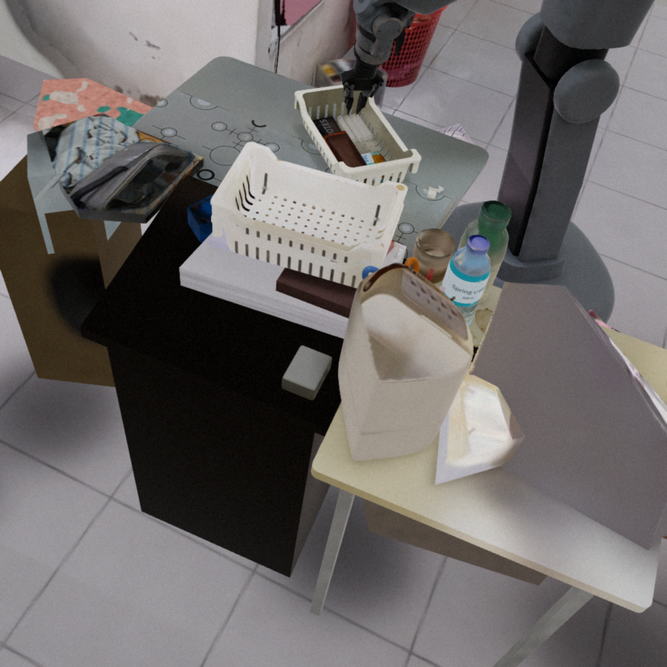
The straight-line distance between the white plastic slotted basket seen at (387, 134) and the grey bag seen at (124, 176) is 1.9 ft.
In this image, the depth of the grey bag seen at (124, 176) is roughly 5.0 ft.
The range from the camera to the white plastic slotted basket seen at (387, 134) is 5.5 ft.
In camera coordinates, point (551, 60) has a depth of 5.4 ft.
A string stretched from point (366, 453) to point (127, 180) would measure 2.6 ft.
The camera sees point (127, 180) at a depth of 5.0 ft.
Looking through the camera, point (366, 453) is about 3.8 ft away.
